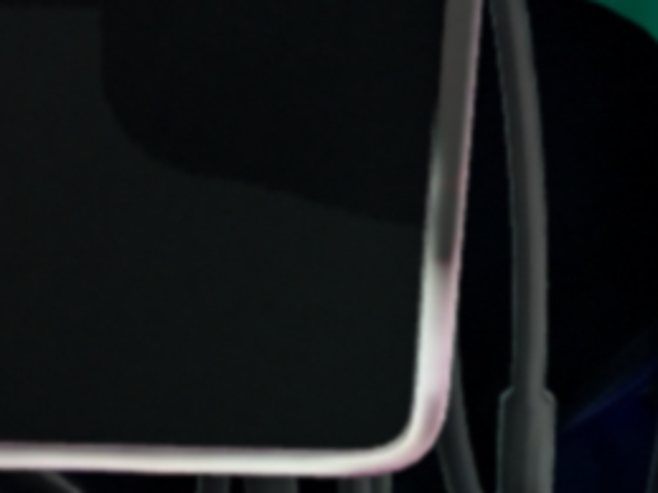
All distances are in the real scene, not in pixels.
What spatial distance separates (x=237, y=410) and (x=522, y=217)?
0.049 meters

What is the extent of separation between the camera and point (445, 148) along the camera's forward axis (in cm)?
18.5

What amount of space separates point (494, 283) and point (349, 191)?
77 millimetres

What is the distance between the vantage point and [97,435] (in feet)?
0.670

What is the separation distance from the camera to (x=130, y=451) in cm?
20.5

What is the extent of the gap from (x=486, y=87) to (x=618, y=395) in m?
0.047

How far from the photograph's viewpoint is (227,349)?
0.198 m

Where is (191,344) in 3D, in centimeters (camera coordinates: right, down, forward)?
(-1.5, 1.1, 19.8)

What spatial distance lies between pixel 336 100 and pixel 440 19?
14 millimetres

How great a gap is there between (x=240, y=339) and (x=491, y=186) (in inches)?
2.78

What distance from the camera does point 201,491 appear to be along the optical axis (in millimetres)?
236

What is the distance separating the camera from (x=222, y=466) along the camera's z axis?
0.676 ft

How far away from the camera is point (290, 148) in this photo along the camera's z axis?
0.607 ft

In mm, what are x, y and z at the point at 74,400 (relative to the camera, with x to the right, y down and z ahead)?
(-29, 18, 201)

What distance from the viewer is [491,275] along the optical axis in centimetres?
26.1

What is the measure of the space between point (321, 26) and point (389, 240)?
2.6 centimetres

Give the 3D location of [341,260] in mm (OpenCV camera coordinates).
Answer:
(1, 2, 193)

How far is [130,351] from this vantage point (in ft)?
0.650
